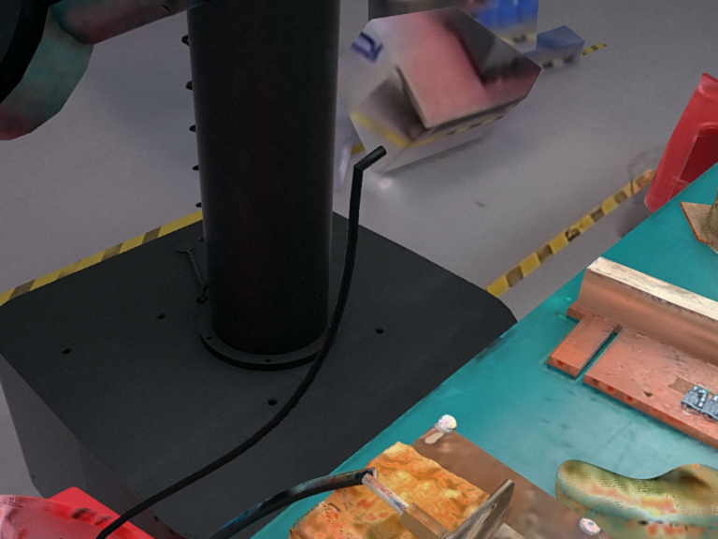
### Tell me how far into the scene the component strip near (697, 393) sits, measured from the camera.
0.390 m.

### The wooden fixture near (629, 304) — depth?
0.434 m.

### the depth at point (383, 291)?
1.053 m.

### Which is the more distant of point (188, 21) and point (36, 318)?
Point (36, 318).

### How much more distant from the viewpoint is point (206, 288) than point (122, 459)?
0.233 m.

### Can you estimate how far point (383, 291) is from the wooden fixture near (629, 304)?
0.632 m.

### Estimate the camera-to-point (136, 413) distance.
0.826 m.

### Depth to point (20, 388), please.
0.893 m.

